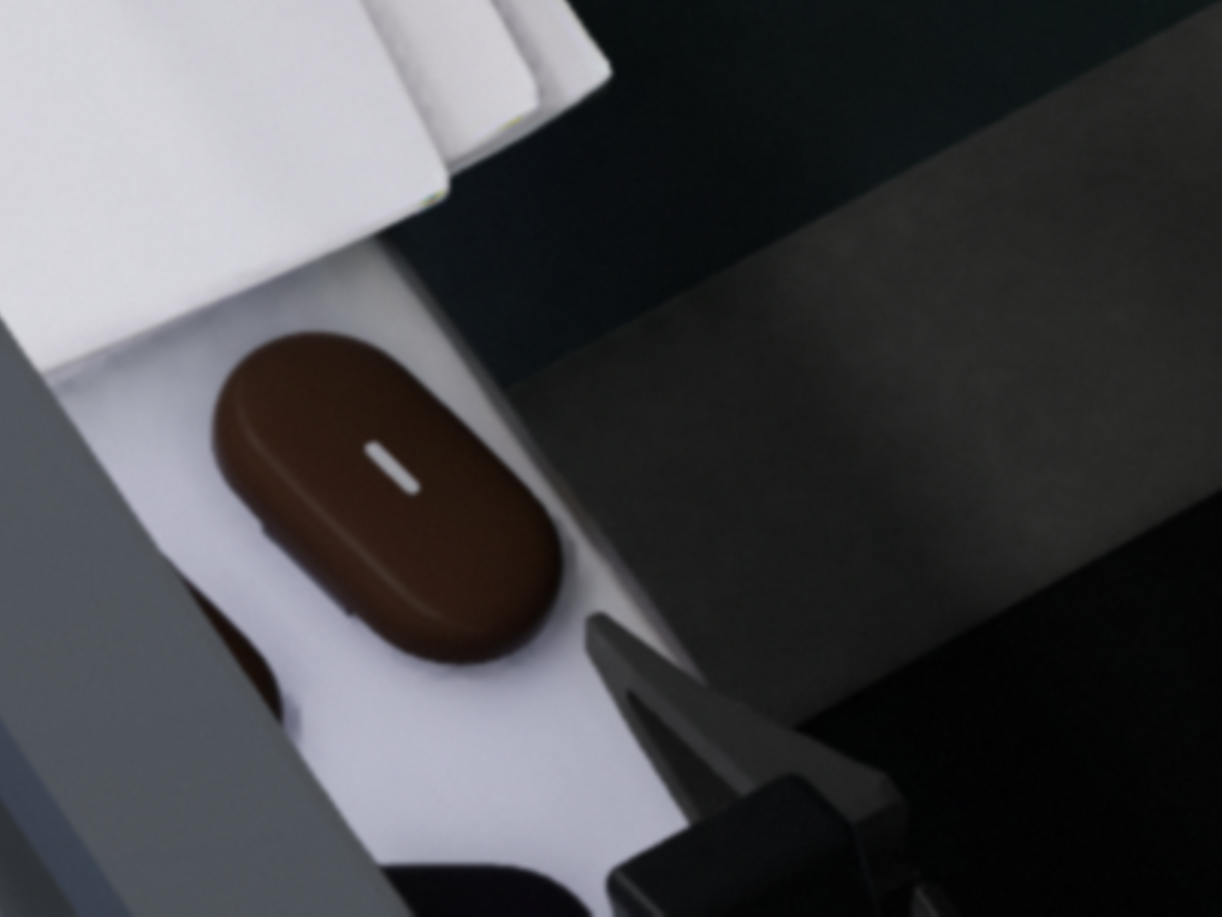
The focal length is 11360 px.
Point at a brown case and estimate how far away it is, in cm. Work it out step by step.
Pixel: (375, 523)
Opposite edges: (244, 359), (527, 642)
Size in pixels = √((527 - 244)² + (642 - 359)²) = 400 px
True size ≈ 8.4 cm
Depth = focal length × true size / size in pixels = 11360 × 8.4 / 400 = 238.6 cm
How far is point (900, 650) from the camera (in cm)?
295.6
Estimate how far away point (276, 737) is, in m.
1.577
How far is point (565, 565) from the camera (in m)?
2.317
